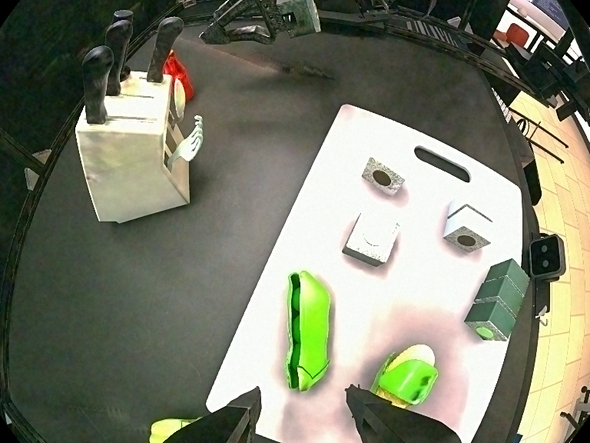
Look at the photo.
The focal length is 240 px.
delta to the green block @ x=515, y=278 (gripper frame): right by 19.9 cm, then up by 4.5 cm, then forward by 3.9 cm
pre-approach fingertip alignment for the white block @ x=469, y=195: right by 15.6 cm, then up by 11.9 cm
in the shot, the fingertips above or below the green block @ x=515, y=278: below
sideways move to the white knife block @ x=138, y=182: left by 13.3 cm
